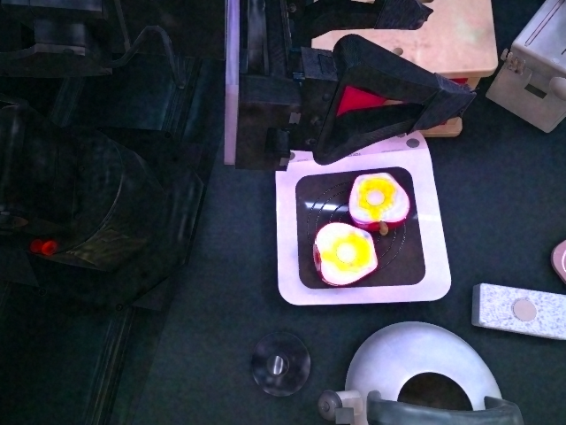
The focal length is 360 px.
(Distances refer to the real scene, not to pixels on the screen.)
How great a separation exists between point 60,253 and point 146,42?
225 millimetres

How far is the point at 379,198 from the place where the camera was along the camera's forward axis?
32.2cm

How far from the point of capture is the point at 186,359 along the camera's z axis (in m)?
0.368

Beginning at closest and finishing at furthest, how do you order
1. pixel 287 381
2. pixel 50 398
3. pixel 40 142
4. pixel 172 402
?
pixel 40 142
pixel 287 381
pixel 172 402
pixel 50 398

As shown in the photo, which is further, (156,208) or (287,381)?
(156,208)

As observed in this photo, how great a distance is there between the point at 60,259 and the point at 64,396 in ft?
0.531

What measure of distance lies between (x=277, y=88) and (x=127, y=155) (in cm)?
26.8

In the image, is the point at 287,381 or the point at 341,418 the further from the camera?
the point at 287,381

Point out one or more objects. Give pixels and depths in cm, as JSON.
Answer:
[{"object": "toy lid", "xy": [277, 358], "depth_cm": 32.9}, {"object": "toy half apple", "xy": [354, 250], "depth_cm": 31.3}, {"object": "white block", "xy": [536, 312], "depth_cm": 30.8}]

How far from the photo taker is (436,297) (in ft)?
1.028

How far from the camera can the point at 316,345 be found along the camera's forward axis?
351 millimetres

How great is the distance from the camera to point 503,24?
419 millimetres

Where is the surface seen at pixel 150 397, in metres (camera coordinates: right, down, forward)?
(-0.132, 0.184, 0.363)

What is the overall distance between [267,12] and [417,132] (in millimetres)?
259

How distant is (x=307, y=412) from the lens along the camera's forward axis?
1.099 ft

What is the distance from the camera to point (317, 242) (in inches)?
12.24

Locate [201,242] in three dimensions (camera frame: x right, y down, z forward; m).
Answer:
(-0.091, 0.033, 0.402)

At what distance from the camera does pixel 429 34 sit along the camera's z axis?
305 mm
